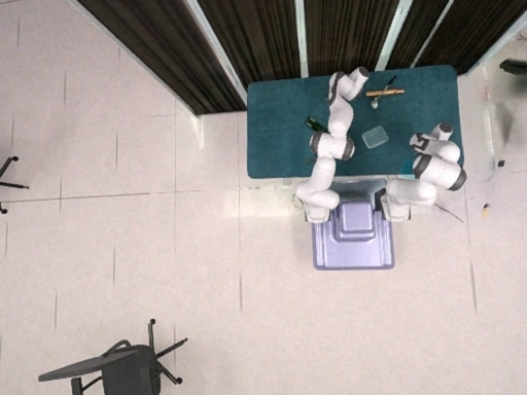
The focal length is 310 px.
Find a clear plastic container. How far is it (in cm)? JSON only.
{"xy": [373, 135], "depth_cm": 208.2}
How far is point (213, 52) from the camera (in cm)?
202.0
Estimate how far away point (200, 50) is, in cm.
199.3
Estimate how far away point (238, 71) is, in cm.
233.6
